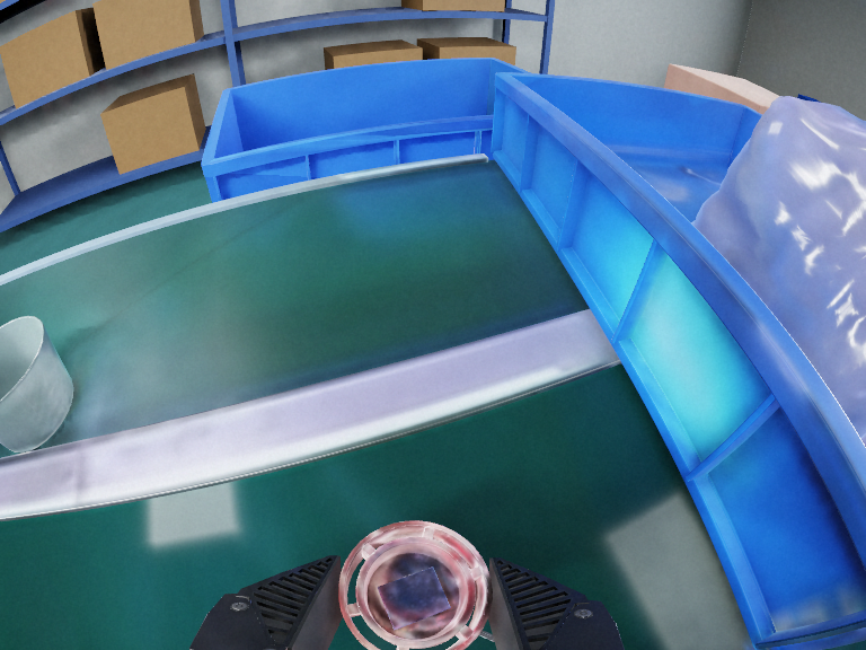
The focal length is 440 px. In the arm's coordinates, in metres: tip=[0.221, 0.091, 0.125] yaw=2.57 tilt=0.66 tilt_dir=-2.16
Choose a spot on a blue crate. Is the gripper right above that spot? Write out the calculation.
Blue crate: at (696, 334)
Going straight down, the gripper lands at: (417, 599)
Error right in the image: about 0.150 m
Error up in the image: about 0.108 m
Image right, in the arm's axes = (cos(yaw), sin(yaw)) = (cos(2.57), sin(2.57)) = (-0.841, 0.541)
Image up, in the arm's axes = (-sin(yaw), cos(yaw)) = (-0.541, -0.841)
Move = error right * image right + error up * image up = 0.150 * (-0.841, 0.541) + 0.108 * (-0.541, -0.841) = (-0.185, -0.010) m
New position = tip + move = (0.221, 0.091) + (-0.185, -0.010) = (0.036, 0.081) m
Length of the move = sqrt((-0.185)^2 + (-0.010)^2) = 0.185 m
Lined up (within 0.02 m)? 0.185 >= 0.02, so no
